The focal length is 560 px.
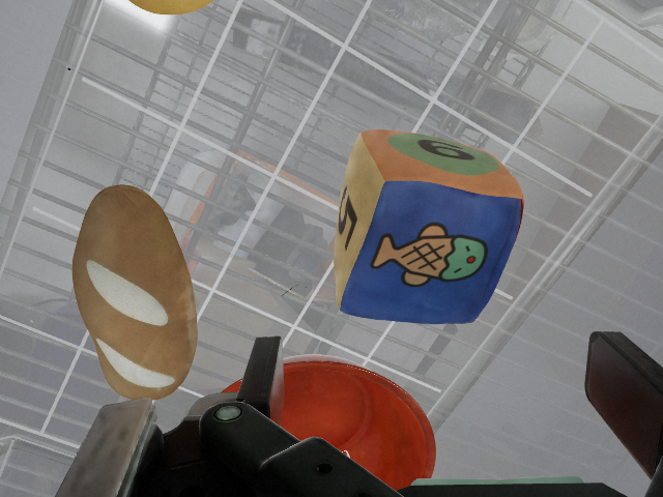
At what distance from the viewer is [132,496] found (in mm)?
92

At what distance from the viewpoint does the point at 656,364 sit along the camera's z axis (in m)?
0.14

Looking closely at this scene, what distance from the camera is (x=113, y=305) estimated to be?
0.30 metres

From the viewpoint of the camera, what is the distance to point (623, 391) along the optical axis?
0.454ft

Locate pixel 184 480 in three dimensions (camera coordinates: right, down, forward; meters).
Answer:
(-0.028, 0.044, 0.106)

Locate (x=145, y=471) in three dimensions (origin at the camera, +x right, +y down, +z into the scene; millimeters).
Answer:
(-33, 40, 99)

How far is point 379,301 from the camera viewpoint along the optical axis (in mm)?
278

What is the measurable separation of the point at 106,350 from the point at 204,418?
228mm

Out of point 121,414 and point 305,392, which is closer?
point 121,414

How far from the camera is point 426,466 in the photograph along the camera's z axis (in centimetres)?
36.2

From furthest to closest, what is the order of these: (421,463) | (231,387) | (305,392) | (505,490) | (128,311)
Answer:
(305,392) → (421,463) → (231,387) → (128,311) → (505,490)

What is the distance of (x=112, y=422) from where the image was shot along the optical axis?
103 mm

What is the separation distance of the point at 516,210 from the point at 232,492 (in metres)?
0.20

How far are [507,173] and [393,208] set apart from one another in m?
0.07

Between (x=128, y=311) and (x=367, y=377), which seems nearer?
(x=128, y=311)

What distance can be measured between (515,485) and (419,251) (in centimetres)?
16.9

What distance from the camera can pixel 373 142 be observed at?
284mm

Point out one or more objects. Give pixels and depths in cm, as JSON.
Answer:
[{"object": "colourful toy cube", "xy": [442, 262], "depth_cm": 26.6}]
